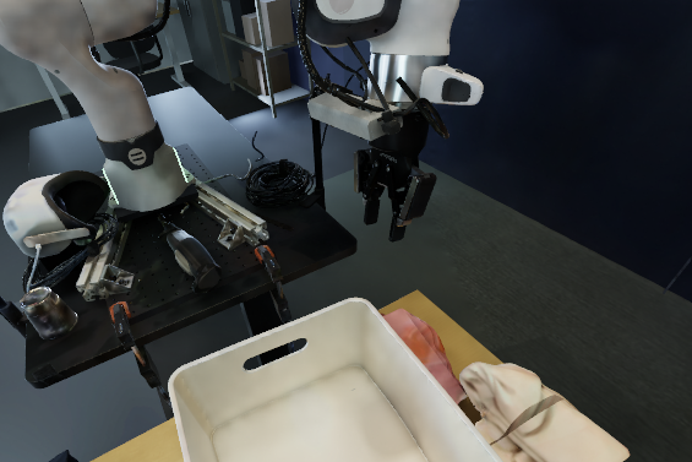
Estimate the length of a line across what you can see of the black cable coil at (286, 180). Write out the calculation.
Physical size ~ 15.4 cm
Opposite edges: (245, 194), (309, 173)
Apparent size = sqrt((309 - 245)**2 + (194 - 173)**2) = 67 px
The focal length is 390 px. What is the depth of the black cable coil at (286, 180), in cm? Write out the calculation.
Distance = focal length * physical size / apparent size = 390 * 15.4 / 67 = 89.6 cm
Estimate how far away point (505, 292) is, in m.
1.785
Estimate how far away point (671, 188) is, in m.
1.515
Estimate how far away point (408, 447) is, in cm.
55.0
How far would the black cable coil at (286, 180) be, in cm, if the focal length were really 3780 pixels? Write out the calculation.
Distance = focal length * physical size / apparent size = 3780 * 15.4 / 67 = 868.8 cm
